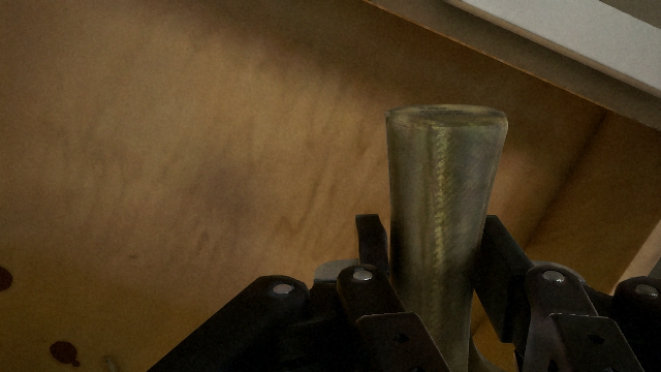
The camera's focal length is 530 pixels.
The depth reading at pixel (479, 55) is 31.4 cm.
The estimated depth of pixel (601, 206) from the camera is 29.7 cm.
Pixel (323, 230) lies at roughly 35.3 cm from the camera.
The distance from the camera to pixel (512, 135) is 33.0 cm.
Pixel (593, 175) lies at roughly 31.5 cm from the camera.
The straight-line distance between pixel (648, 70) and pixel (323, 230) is 21.2 cm.
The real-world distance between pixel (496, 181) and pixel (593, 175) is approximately 5.6 cm.
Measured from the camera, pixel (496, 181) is 34.0 cm away.
